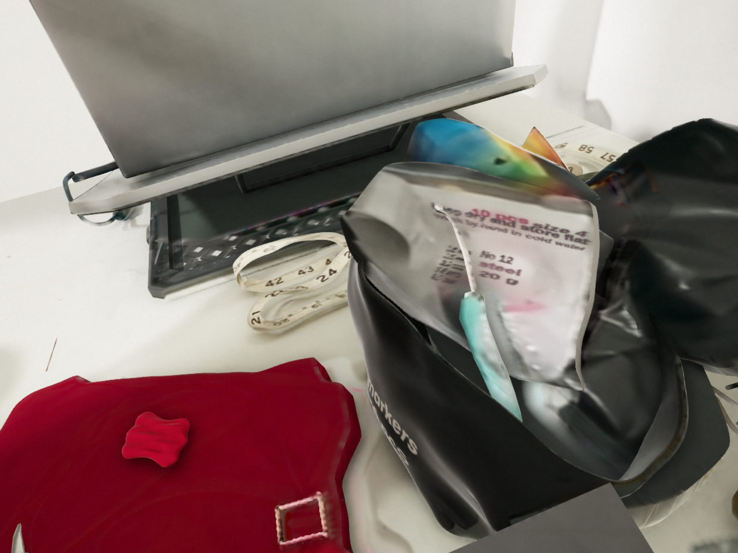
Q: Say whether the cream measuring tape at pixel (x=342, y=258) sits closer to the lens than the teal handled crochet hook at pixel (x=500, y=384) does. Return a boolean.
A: False
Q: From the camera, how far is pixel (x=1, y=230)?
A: 20.3 inches.
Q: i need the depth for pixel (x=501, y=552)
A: 3.9 inches.
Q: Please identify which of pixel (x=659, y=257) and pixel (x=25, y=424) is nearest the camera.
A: Pixel (x=659, y=257).
